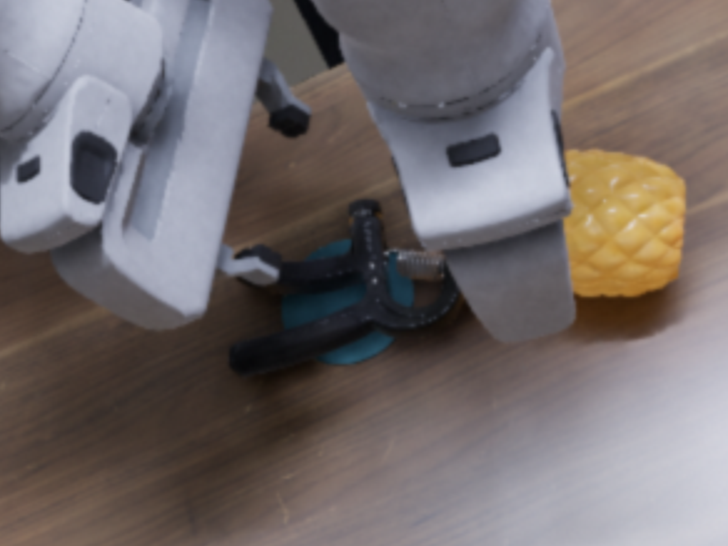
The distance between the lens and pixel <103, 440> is 777 millimeters.
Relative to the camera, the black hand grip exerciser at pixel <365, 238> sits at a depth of 765 millimeters.
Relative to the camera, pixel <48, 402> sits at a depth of 801 millimeters.
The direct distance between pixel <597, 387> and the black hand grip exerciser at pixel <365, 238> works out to 170 millimeters.
